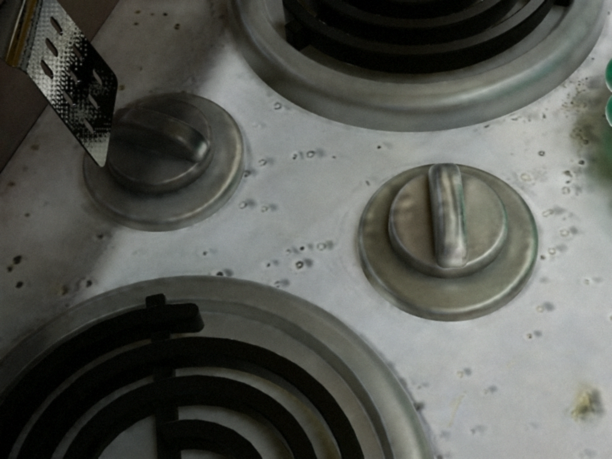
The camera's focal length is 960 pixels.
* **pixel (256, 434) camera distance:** 25.5 cm
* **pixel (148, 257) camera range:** 29.3 cm
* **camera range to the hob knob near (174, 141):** 29.4 cm
